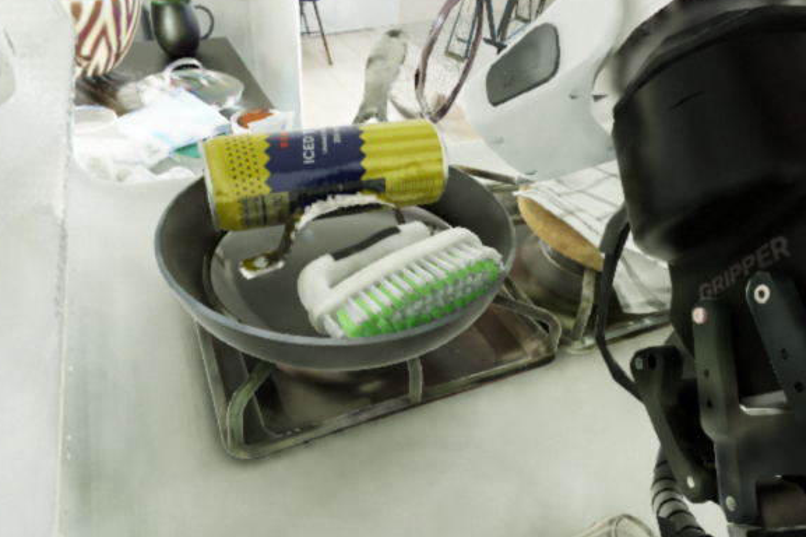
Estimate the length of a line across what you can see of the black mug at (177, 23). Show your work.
Real size ~ 13.8 cm
Endpoints: (151, 23), (215, 23)
Size in the image = 215 - 151 = 64 px
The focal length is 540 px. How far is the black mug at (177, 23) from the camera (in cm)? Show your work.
Depth = focal length * real size / size in the image = 540 * 13.8 / 64 = 116.4 cm
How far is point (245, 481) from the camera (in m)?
0.27
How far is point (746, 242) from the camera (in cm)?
15.9
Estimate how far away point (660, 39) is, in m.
0.17
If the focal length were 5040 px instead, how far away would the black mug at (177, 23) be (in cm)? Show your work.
Depth = focal length * real size / size in the image = 5040 * 13.8 / 64 = 1086.8 cm
